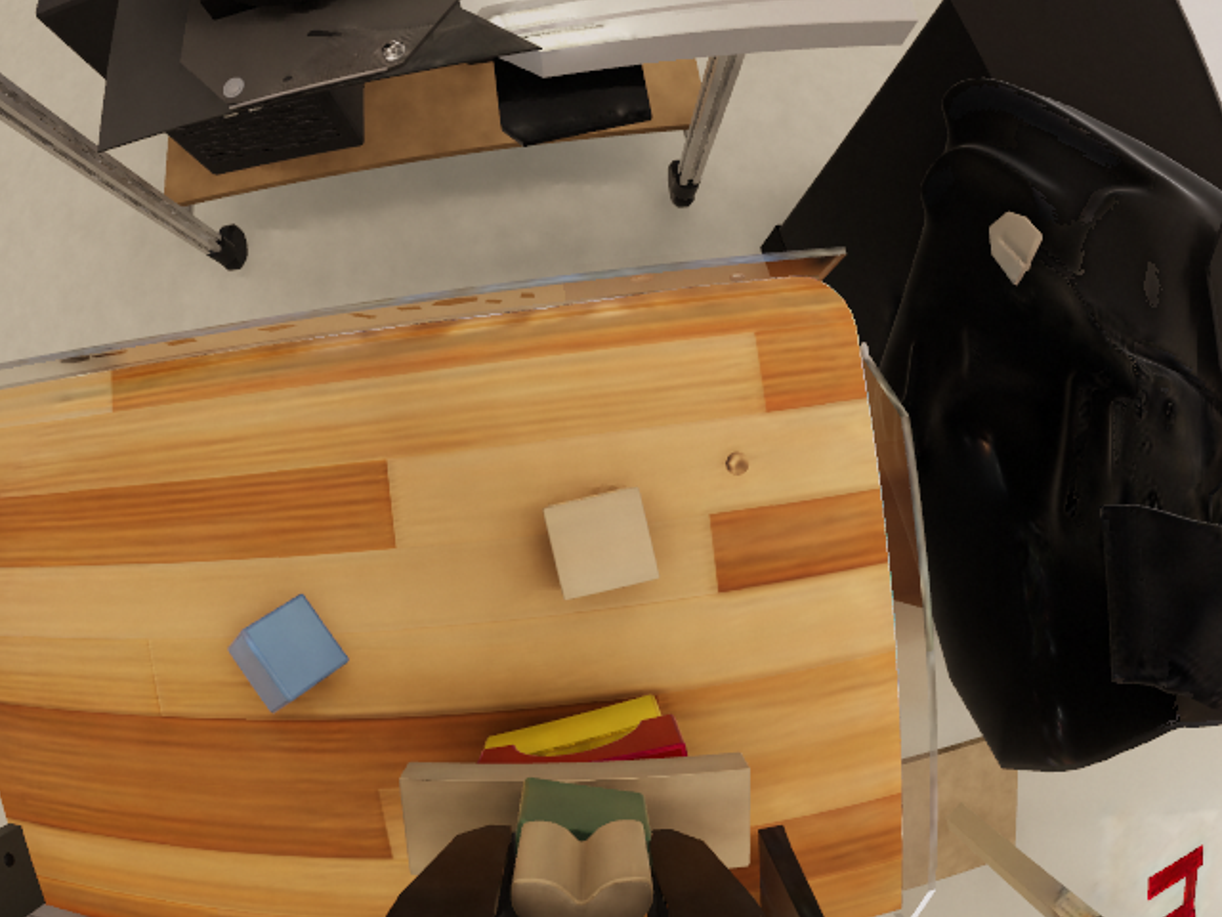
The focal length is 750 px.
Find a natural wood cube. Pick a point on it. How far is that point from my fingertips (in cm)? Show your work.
Where the fingertips would meet: pixel (582, 870), depth ≈ 13.0 cm
Natural wood cube: pixel (590, 532), depth ≈ 22.1 cm
Forward = object depth - fingertip depth = 22.1 - 13.0 = 9.1 cm
Right of the fingertips ≈ 0.2 cm
Down from the fingertips ≈ -5.4 cm
Straight-line distance = √(forward² + right² + down²) = √(9.1² + 0.2² + (-5.4)²) = 10.6 cm
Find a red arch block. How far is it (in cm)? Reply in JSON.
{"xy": [671, 744], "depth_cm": 18.4}
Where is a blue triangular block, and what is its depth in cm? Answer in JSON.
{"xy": [275, 648], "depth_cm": 22.9}
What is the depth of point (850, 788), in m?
0.237
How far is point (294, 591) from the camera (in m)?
0.247
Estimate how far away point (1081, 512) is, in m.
0.313
